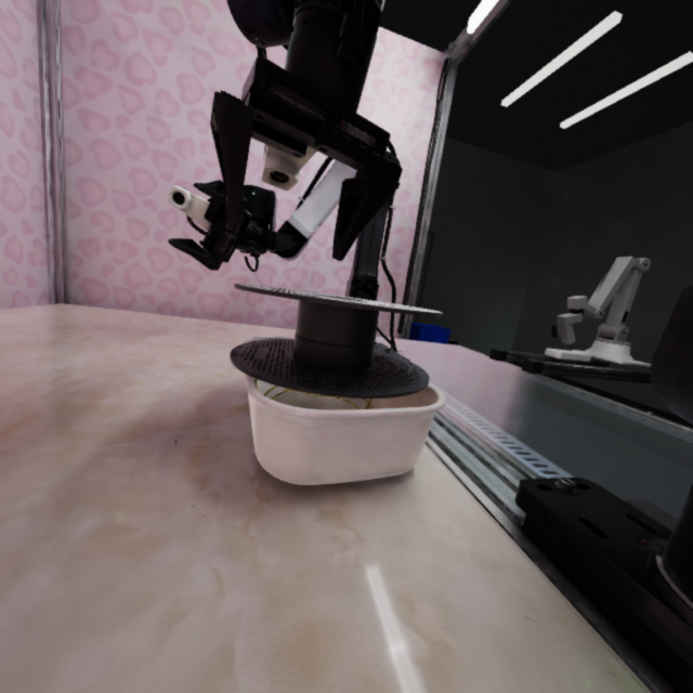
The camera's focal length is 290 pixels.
Query: The spot at pixel (206,675) or the dark grey spool at (348,363), farther from camera?
Result: the dark grey spool at (348,363)
Query: What is the true 3D distance from the spot at pixel (206,675) to the dark grey spool at (348,363)?
Result: about 7.8 inches
Query: How far is the spot at pixel (456,501) located from the spot at pixel (295,616)?
Result: about 5.5 inches
Query: What's the as-the-crow-flies distance from the spot at pixel (396,186) to the spot at pixel (615,266)?
Result: about 37.6 inches
Query: Looking at this photo, what's the depth of the spot at pixel (295,616)?
Result: about 5.0 inches
Query: what's the real distance the spot at pixel (74,560) to the spot at pixel (355,75)
Result: about 12.9 inches
Query: I'd like to know which is nearer the camera: the spot at pixel (615,266) or the spot at pixel (74,560).
Result: the spot at pixel (74,560)
Query: How much distance separates the camera from the spot at pixel (355,75)?
Result: about 7.9 inches
